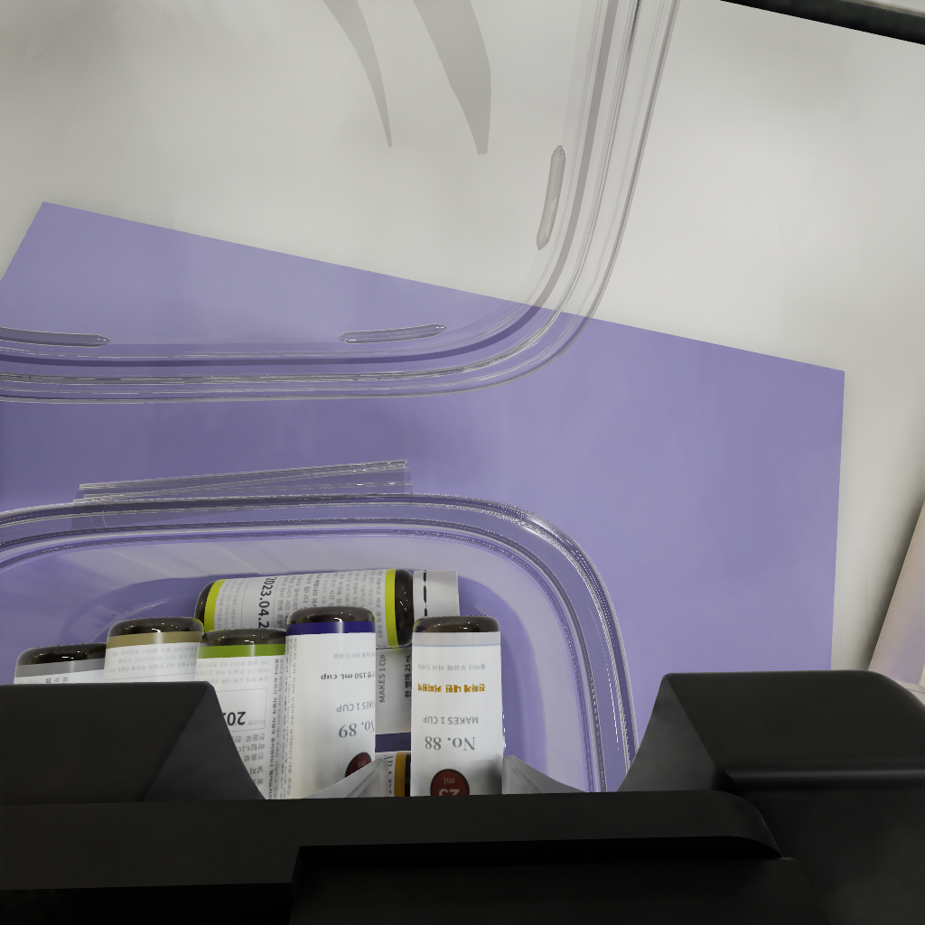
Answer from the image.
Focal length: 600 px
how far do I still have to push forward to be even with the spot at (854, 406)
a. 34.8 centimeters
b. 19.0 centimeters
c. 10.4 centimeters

c

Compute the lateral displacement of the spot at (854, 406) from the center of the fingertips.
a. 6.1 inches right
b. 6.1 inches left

a

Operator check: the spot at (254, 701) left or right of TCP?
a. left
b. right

a

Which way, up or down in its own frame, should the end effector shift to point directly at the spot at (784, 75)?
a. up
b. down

a

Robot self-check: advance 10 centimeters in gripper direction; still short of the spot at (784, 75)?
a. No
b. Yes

b

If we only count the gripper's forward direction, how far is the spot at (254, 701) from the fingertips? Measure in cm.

0.8 centimeters.

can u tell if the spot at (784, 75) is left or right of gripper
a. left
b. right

b

